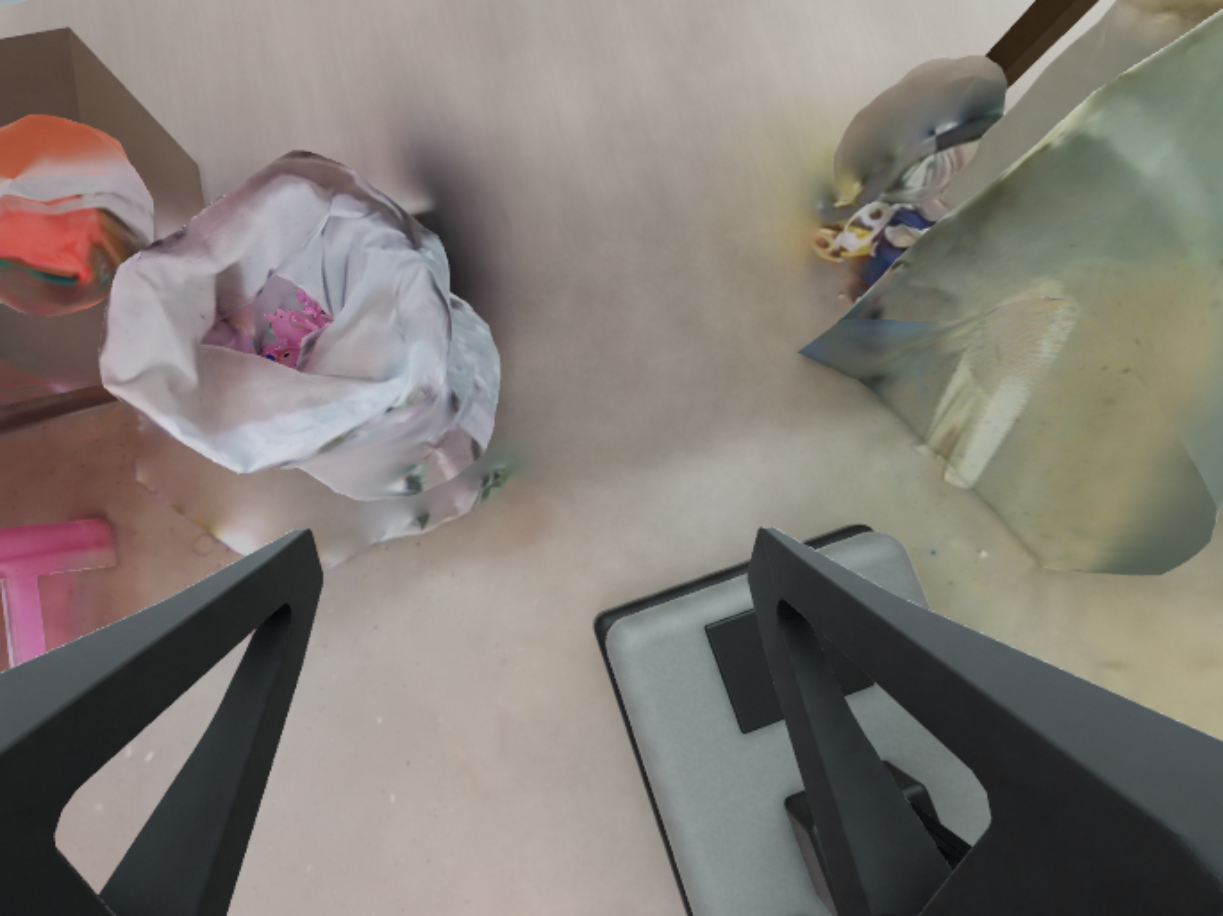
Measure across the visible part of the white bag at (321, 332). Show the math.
Actual span ≈ 35.3 cm
Endpoints: (222, 465), (410, 215)
Span in the image = √((410 − 222)² + (465 − 215)²) = 313 px
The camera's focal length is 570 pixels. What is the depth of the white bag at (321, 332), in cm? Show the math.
Distance from the camera = focal length × actual span / span in the image = 570 × 35.3 / 313 = 64.3 cm
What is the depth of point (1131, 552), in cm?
84.2
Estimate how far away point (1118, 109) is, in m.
0.58
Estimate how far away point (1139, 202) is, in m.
0.58
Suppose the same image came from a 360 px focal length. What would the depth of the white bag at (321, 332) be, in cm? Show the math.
Distance from the camera = focal length × actual span / span in the image = 360 × 35.3 / 313 = 40.6 cm
